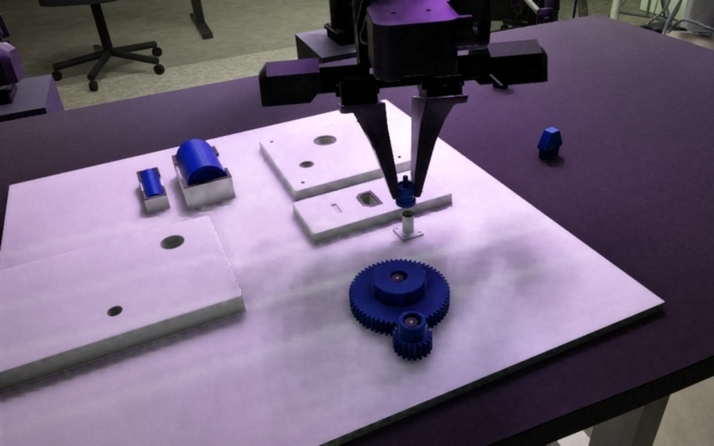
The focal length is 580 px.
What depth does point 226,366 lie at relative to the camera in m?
0.330

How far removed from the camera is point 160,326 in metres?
0.347

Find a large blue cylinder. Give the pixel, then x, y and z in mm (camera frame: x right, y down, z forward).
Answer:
[206, 168], at (-121, -44, 470)

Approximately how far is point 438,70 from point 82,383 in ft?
0.871

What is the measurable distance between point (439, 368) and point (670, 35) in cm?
176.1

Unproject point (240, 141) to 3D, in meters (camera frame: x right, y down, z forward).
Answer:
(-0.116, -0.081, 0.580)

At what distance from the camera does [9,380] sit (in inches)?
12.74

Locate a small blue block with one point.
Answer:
[549, 136]

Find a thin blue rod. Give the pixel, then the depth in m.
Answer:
(149,180), 0.493 m

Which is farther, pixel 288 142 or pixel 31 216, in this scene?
pixel 288 142

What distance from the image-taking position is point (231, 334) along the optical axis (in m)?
0.352

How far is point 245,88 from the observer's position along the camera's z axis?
72.3 cm

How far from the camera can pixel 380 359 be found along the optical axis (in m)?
0.328

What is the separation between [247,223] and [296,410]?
18.8 cm

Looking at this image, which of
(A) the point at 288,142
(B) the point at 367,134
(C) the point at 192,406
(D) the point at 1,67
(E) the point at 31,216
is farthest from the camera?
(A) the point at 288,142

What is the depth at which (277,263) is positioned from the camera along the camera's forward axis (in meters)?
0.409

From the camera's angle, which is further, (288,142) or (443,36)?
(288,142)

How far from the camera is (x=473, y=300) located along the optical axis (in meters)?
0.364

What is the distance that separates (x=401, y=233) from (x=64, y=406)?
239 millimetres

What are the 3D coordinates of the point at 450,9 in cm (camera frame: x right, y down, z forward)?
(5.3, -12.1, 32.9)
